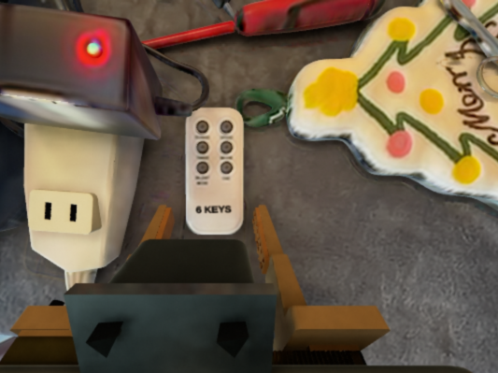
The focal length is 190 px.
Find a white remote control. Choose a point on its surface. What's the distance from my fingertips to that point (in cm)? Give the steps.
Where the fingertips would meet: at (212, 214), depth ≈ 11.7 cm
White remote control: at (219, 191), depth ≈ 12.5 cm
Forward = object depth − fingertip depth = 12.5 − 11.7 = 0.8 cm
Right of the fingertips ≈ 0.4 cm
Down from the fingertips ≈ -1.4 cm
Total distance = √(forward² + right² + down²) = √(0.8² + 0.4² + (-1.4)²) = 1.7 cm
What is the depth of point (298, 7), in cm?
11.0
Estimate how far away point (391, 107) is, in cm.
11.6
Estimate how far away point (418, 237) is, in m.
0.132
